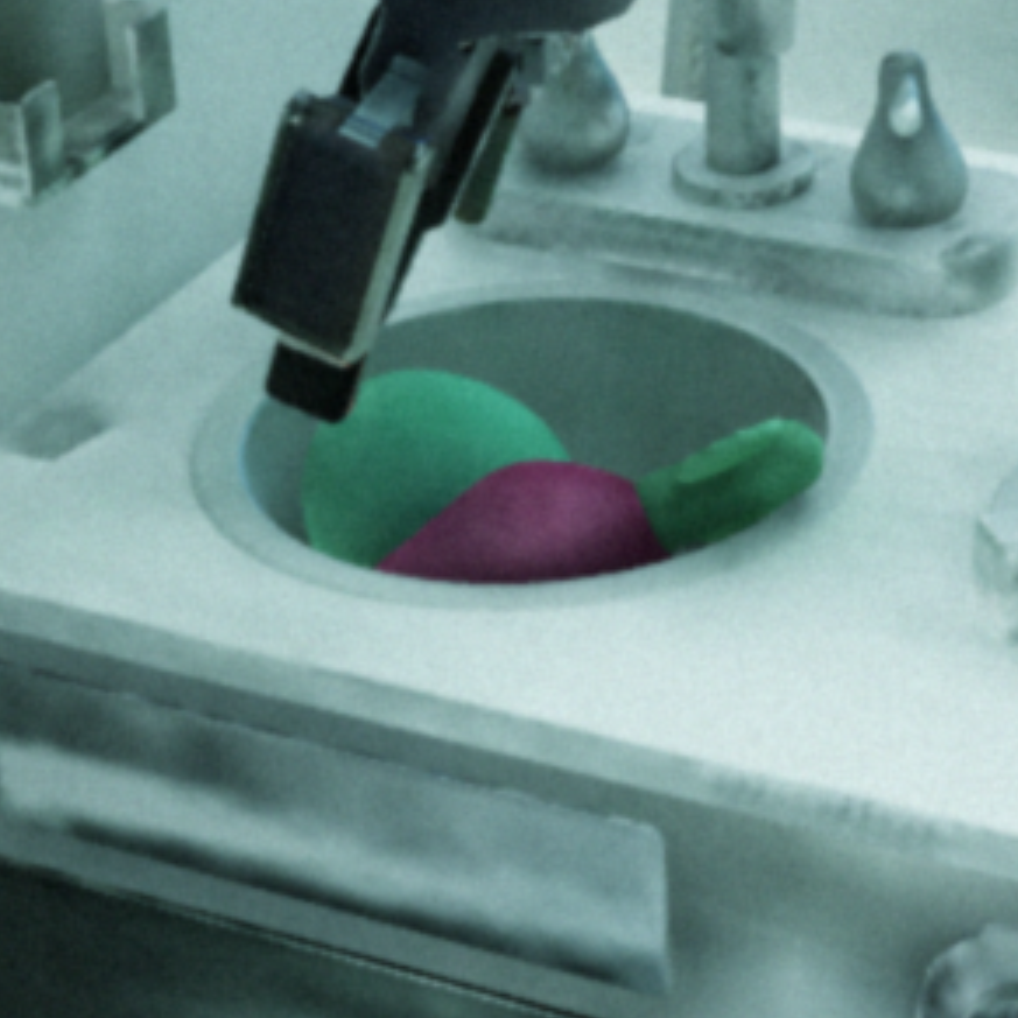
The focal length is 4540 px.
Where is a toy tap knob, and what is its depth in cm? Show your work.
Pixel: (897, 169)
Opposite edges: (909, 49), (909, 226)
Size in the image = 226 - 49 = 177 px
True size ≈ 4.4 cm
Depth = focal length · true size / size in the image = 4540 · 4.4 / 177 = 112.9 cm
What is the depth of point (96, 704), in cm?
105.9
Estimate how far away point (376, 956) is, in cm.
105.4
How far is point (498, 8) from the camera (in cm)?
98.5
